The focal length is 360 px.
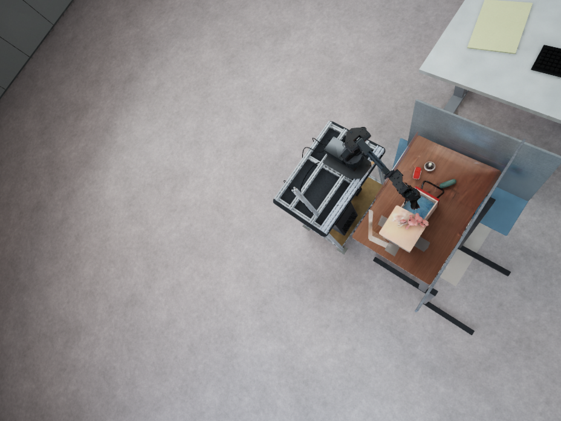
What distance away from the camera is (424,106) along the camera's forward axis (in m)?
1.675

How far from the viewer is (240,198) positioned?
2810 mm

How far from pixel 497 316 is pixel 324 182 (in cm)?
126.5

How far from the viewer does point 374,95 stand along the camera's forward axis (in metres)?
2.673

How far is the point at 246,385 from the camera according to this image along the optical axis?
241.6 cm

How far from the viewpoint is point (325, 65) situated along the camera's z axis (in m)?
2.882

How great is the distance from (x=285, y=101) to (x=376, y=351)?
1.949m

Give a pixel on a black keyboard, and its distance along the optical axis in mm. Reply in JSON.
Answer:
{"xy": [553, 57], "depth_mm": 1606}

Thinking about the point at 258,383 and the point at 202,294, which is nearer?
the point at 258,383

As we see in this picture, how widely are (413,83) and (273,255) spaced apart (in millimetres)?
1595

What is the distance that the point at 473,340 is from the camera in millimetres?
2063

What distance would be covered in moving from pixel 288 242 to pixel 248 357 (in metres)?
0.814

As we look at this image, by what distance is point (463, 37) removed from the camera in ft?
5.883

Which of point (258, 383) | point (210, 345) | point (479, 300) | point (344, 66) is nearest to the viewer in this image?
point (479, 300)

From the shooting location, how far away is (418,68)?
2618 millimetres

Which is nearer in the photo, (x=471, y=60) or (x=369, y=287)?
(x=471, y=60)

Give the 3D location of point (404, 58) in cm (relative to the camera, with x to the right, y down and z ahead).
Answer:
(92.4, -112.7, 267.2)

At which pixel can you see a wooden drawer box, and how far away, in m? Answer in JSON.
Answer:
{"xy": [400, 239], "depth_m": 1.575}

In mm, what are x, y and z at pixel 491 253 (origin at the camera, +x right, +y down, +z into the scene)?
(1257, 253, 2150)
